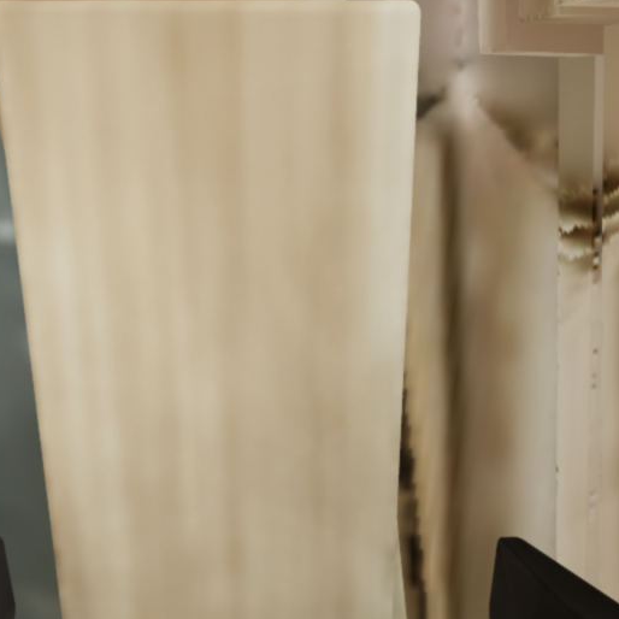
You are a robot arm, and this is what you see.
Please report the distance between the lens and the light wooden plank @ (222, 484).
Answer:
roughly 3.9 in
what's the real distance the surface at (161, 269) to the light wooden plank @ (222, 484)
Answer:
roughly 1.2 in
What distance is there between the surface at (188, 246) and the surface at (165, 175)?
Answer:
roughly 0.3 in
